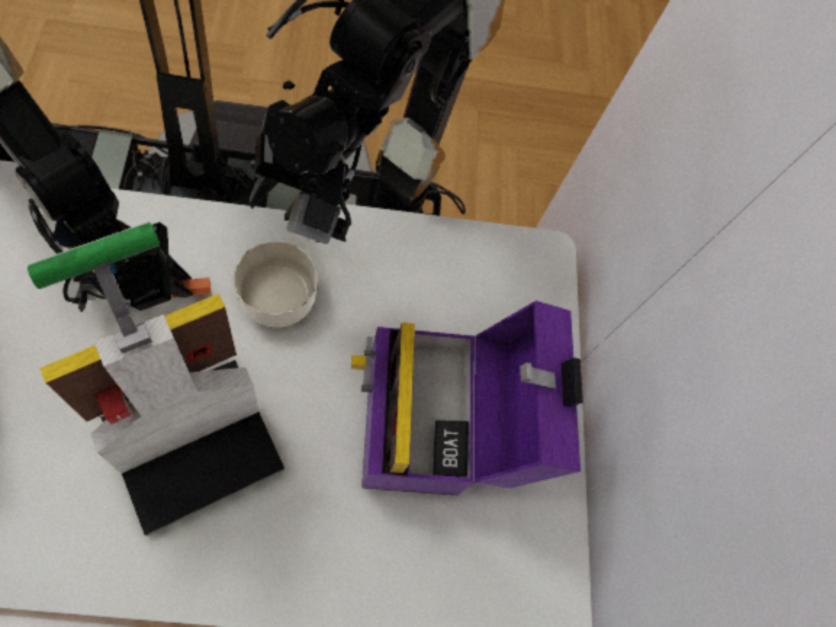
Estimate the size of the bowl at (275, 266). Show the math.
True span ~ 12.0 cm
Edge pixels: (275, 240), (275, 326)
Span in pixels = 326 - 240 = 86 px
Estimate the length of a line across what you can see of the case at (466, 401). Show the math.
True span ~ 25.2 cm
Edge pixels: (367, 414), (581, 386)
Span in pixels = sqrt((581 - 367)**2 + (414 - 386)**2) = 216 px
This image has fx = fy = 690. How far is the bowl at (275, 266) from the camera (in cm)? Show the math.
Distance = focal length * true span / span in pixels = 690 * 12.0 / 86 = 96.3 cm
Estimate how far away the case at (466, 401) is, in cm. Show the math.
Distance = focal length * true span / span in pixels = 690 * 25.2 / 216 = 80.5 cm
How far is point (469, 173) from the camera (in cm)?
198.6
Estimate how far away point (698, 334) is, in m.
0.697
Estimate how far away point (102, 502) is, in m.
0.845
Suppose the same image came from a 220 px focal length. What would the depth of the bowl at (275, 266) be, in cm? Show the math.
Distance = focal length * true span / span in pixels = 220 * 12.0 / 86 = 30.7 cm
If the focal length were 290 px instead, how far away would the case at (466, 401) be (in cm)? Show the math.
Distance = focal length * true span / span in pixels = 290 * 25.2 / 216 = 33.8 cm
